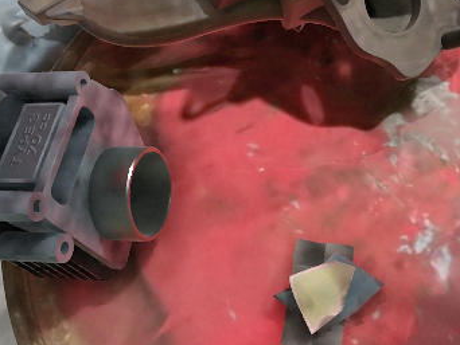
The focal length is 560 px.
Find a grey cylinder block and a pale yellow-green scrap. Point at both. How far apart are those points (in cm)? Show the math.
Grey cylinder block: pixel (32, 204), depth ~ 26.5 cm
Pale yellow-green scrap: pixel (326, 285), depth ~ 31.9 cm
Difference in the image plane ~ 14.9 cm
Depth difference = 31.9 - 26.5 = 5.4 cm
Total distance = sqrt(difference in the image plane**2 + depth difference**2) = sqrt(14.9**2 + 5.4**2) = 15.8 cm
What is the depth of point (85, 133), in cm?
31.1
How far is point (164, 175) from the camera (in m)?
0.350
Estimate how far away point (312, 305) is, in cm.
31.4
